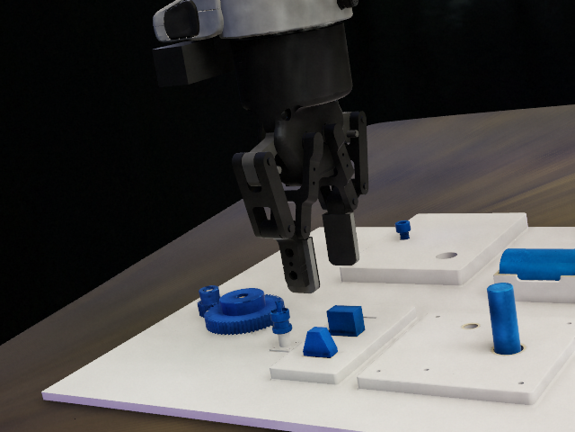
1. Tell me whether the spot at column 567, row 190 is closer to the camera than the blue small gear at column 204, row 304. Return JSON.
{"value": false}
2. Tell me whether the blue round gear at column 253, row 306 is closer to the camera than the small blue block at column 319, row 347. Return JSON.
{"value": false}
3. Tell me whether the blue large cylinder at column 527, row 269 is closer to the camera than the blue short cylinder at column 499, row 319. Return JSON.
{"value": false}
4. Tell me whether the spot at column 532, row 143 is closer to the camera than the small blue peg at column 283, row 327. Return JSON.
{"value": false}
